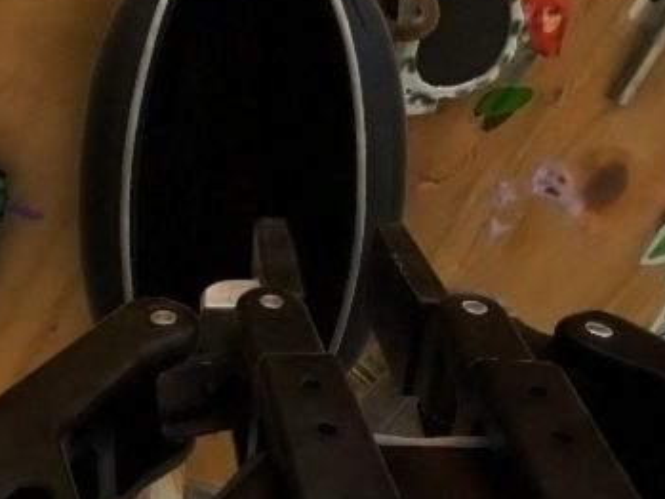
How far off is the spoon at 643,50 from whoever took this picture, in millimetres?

319

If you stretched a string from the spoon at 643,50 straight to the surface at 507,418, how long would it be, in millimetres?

258

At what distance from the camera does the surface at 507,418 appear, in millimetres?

100

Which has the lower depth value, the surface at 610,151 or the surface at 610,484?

surface at 610,484

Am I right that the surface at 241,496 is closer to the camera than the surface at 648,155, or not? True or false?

True

